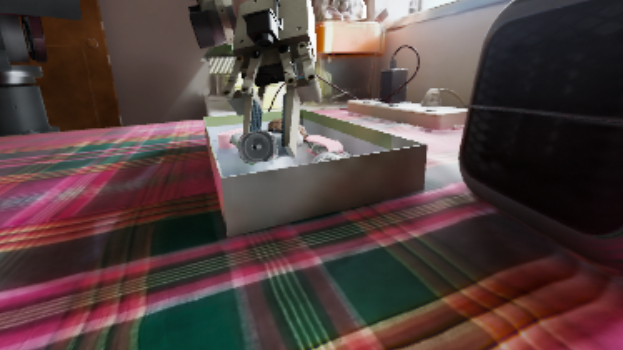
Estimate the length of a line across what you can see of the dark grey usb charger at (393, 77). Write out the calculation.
True span: about 9.9 cm
Endpoints: (393, 55), (393, 103)
Apparent span = 103 - 55 = 48 px
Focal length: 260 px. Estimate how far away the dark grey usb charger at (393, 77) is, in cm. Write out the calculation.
Depth = focal length * true span / apparent span = 260 * 9.9 / 48 = 53.6 cm
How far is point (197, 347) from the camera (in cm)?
9.3
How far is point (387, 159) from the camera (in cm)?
18.8
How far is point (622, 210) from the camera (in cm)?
10.6
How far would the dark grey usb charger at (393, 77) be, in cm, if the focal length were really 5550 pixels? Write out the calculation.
Depth = focal length * true span / apparent span = 5550 * 9.9 / 48 = 1144.7 cm
